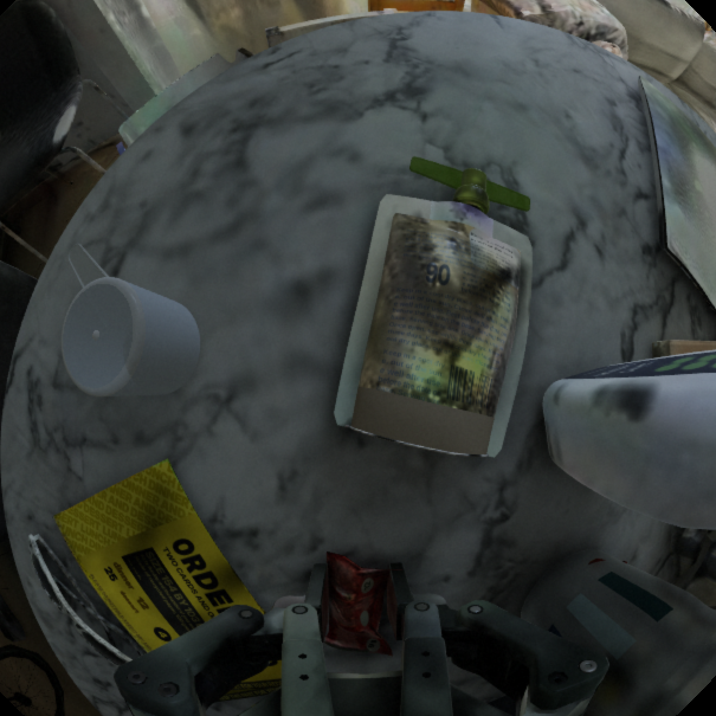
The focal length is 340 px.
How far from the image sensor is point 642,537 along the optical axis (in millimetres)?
141

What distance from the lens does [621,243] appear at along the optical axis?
151 mm

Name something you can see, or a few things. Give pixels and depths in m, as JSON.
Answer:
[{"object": "small white translucent cup", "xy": [117, 322], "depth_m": 0.095}, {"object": "chair", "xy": [21, 166], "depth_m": 0.442}, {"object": "pale flat sheet", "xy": [708, 247], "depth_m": 0.140}, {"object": "red packet", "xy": [355, 626], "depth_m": 0.128}, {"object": "yellow flat packet", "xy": [143, 540], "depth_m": 0.134}, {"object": "food pouch", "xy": [423, 286], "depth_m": 0.121}]

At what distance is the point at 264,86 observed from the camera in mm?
152

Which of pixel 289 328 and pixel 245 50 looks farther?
pixel 245 50

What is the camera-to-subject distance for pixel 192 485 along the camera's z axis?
0.14 m

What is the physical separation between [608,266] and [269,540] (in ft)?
0.76

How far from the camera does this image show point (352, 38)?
15.7cm

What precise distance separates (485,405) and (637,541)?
0.17 meters

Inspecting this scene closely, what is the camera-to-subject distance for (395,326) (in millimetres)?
120

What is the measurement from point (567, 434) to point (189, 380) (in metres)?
0.17

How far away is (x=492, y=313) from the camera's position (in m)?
0.12

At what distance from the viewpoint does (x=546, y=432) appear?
5.67 inches

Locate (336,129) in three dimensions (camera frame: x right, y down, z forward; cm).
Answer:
(-1.1, -12.2, 15.1)

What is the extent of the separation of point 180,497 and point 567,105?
34.0 cm

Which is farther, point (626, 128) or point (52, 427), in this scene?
point (626, 128)

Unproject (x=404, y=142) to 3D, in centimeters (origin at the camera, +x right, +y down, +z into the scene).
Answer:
(2.5, -11.4, 15.1)

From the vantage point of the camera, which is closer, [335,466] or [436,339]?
[436,339]
